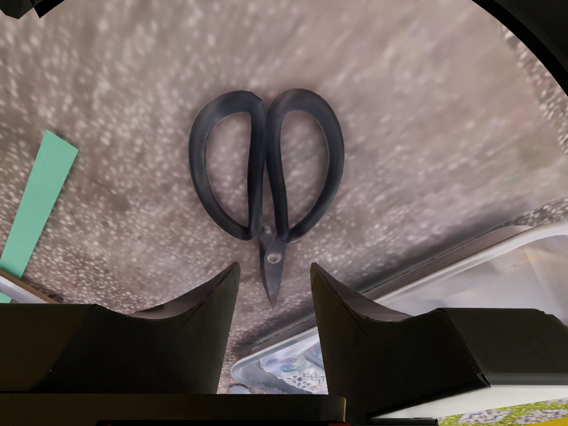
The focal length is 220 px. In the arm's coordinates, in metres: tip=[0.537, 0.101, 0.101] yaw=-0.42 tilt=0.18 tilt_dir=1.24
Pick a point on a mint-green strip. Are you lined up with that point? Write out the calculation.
Mint-green strip: pixel (41, 197)
Where the gripper would land: (275, 252)
Error right in the image ~ -0.142 m
Error up in the image ~ 0.036 m
Image right, in the arm's axes = (cos(yaw), sin(yaw)) = (cos(-0.42), sin(-0.42)) = (0.913, -0.408)
Image up, in the arm's axes = (-sin(yaw), cos(yaw)) = (0.408, 0.913)
Move = error right * image right + error up * image up = -0.142 * (0.913, -0.408) + 0.036 * (0.408, 0.913) = (-0.115, 0.091) m
Goal = tip + move = (0.537, 0.101) + (-0.115, 0.091) = (0.422, 0.192) m
Distance to move = sqrt((-0.115)**2 + 0.091**2) = 0.147 m
Lined up (within 0.02 m)? 0.147 >= 0.02, so no
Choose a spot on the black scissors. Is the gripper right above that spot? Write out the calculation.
Black scissors: pixel (272, 129)
Where the gripper would land: (275, 252)
Error right in the image ~ -0.002 m
Error up in the image ~ 0.080 m
Image right, in the arm's axes = (cos(yaw), sin(yaw)) = (cos(-0.42), sin(-0.42)) = (0.913, -0.408)
Image up, in the arm's axes = (-sin(yaw), cos(yaw)) = (0.408, 0.913)
Move = error right * image right + error up * image up = -0.002 * (0.913, -0.408) + 0.080 * (0.408, 0.913) = (0.031, 0.074) m
Goal = tip + move = (0.537, 0.101) + (0.031, 0.074) = (0.568, 0.175) m
Distance to move = sqrt(0.031**2 + 0.074**2) = 0.080 m
Lined up (within 0.02 m)? 0.080 >= 0.02, so no
